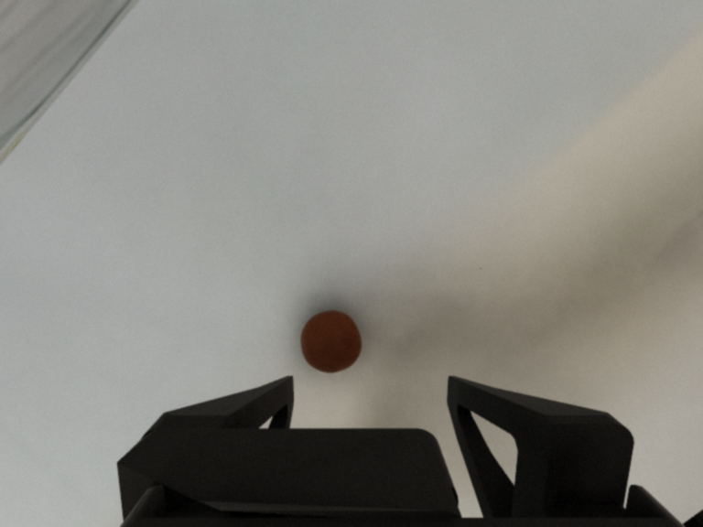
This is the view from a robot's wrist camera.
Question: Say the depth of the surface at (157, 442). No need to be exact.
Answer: 8 centimetres

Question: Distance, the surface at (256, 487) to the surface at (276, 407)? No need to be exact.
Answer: 6 centimetres

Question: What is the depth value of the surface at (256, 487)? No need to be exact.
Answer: 7 centimetres

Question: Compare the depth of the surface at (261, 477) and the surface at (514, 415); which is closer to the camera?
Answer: the surface at (261, 477)

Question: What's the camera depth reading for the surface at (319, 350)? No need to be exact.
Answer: 21 centimetres

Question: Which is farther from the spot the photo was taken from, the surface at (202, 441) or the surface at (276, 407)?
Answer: the surface at (276, 407)

